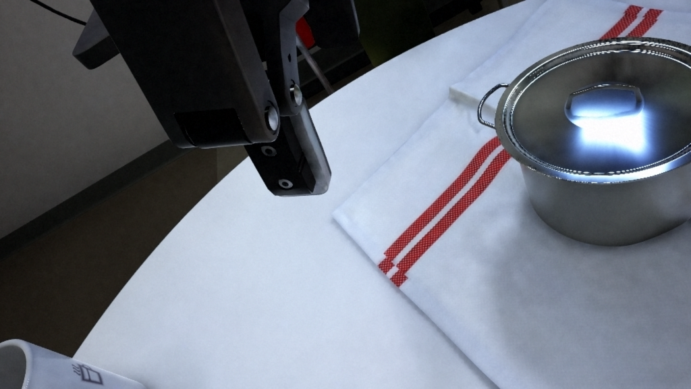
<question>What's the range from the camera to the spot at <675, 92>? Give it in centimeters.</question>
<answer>20.5 cm.</answer>
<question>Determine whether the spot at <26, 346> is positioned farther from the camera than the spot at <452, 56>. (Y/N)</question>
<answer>N.</answer>
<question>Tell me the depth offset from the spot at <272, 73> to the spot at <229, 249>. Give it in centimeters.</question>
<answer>27.4 cm.</answer>
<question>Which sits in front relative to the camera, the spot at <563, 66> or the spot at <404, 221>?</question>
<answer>The spot at <563, 66>.</answer>
